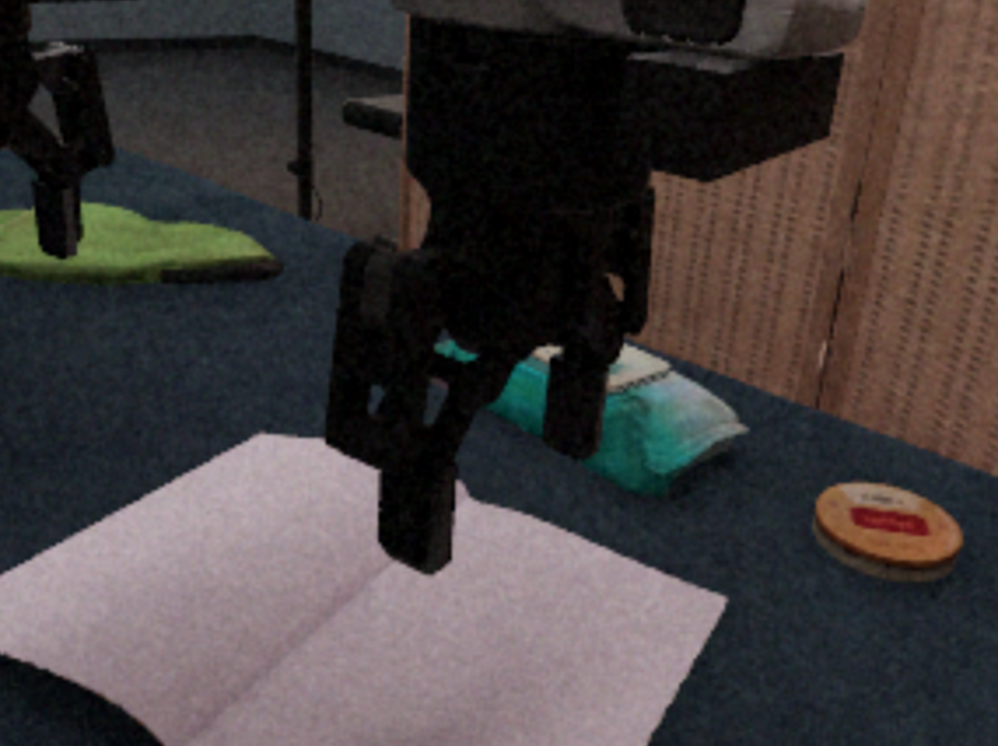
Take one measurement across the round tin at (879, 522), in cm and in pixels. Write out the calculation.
Physical size ≈ 7.8 cm
Edge pixels: (816, 501), (959, 549)
Size in the image = √((959 - 816)² + (549 - 501)²) = 151 px
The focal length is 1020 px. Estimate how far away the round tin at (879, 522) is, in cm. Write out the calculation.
Distance = focal length · physical size / size in the image = 1020 · 7.8 / 151 = 52.7 cm
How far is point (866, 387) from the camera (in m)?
1.171
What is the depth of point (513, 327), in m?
0.297
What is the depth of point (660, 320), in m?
1.412
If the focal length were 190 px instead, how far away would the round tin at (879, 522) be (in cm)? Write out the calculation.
Distance = focal length · physical size / size in the image = 190 · 7.8 / 151 = 9.8 cm
